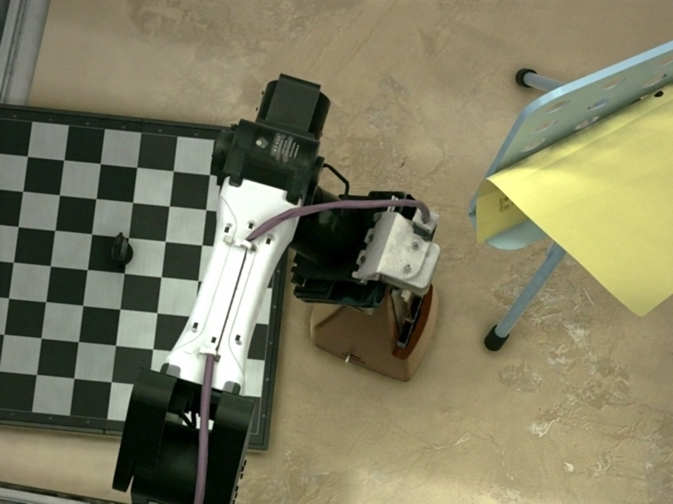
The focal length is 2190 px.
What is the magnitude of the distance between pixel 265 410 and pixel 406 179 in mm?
274

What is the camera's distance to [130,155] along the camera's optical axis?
2122 mm

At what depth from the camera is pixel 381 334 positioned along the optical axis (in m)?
2.003

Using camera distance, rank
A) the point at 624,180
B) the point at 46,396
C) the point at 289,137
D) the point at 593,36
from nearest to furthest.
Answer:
the point at 624,180, the point at 289,137, the point at 46,396, the point at 593,36

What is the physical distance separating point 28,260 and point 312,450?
0.326m

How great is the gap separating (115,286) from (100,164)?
0.123 meters

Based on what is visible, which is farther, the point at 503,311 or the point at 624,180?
the point at 503,311

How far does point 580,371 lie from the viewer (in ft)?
6.943

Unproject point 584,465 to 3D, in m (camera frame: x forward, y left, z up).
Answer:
(2.094, -0.237, -0.204)

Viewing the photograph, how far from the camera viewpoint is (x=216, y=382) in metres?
1.620

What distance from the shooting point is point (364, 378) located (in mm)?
2104

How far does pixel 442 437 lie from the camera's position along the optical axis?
2093 millimetres

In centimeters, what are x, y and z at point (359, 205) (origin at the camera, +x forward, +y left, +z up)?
(164.3, -1.7, 3.5)

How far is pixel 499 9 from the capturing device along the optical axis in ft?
7.230

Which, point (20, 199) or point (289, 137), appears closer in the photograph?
point (289, 137)

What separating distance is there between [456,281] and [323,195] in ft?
1.129

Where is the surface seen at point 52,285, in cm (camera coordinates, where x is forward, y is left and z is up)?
(208.7, 27.0, -3.2)

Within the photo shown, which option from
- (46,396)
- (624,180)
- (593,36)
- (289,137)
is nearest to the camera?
(624,180)

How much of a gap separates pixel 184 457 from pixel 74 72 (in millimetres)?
628

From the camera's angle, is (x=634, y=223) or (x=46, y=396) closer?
(x=634, y=223)

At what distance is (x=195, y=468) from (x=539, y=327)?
570mm

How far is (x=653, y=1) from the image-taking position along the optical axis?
2214 mm

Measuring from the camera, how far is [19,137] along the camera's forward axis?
2.121 meters
